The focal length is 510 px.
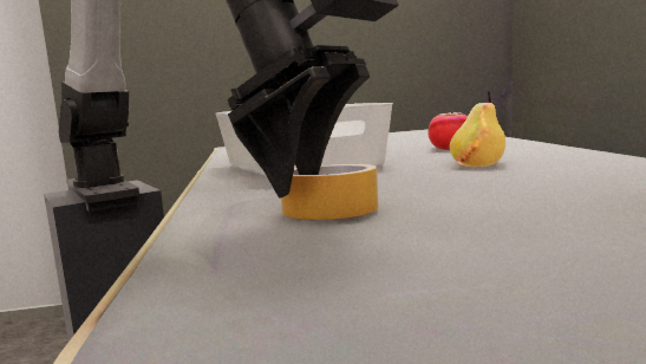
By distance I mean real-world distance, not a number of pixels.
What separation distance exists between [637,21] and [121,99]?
60.20 inches

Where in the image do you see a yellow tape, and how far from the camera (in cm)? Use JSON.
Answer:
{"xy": [311, 197], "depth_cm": 46.8}

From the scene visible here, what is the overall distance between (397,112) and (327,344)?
2078mm

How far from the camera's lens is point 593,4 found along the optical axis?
1731 mm

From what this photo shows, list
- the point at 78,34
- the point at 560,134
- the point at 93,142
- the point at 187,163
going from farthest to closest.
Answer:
1. the point at 187,163
2. the point at 560,134
3. the point at 93,142
4. the point at 78,34

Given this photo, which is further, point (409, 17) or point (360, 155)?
point (409, 17)

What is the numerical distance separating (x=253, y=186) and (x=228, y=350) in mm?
457

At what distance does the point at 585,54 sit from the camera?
5.878 feet

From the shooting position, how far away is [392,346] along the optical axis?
0.23 m

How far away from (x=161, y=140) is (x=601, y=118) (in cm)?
163.0

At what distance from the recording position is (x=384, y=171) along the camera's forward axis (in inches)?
28.81

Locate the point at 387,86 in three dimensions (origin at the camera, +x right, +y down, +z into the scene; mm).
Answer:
(280, -411, 2231)

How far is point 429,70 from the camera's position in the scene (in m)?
2.25

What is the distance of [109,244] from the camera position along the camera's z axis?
0.69 metres

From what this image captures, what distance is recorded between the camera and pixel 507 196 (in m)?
0.52

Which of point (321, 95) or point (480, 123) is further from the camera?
point (480, 123)

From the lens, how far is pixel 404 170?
2.395 ft

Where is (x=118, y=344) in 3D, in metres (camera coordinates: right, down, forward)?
(-0.103, 0.082, 0.252)
